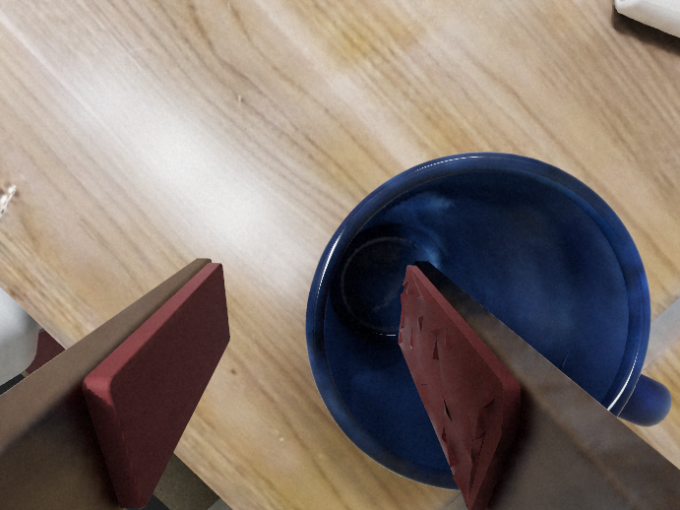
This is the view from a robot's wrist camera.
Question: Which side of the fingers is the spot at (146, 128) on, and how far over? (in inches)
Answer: Left 3.7 inches

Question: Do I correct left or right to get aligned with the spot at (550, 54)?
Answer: Right

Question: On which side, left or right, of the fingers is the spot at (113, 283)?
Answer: Left

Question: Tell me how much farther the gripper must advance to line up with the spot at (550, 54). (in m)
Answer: 0.131 meters

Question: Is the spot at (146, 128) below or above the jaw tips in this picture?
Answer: Above

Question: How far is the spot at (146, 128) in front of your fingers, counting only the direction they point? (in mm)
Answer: 119 millimeters

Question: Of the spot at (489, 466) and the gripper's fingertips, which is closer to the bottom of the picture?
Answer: The spot at (489, 466)

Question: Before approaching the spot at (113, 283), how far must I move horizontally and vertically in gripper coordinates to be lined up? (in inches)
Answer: Left 4.6 inches; down 1.3 inches

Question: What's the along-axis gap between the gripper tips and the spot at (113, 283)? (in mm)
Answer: 96 millimeters

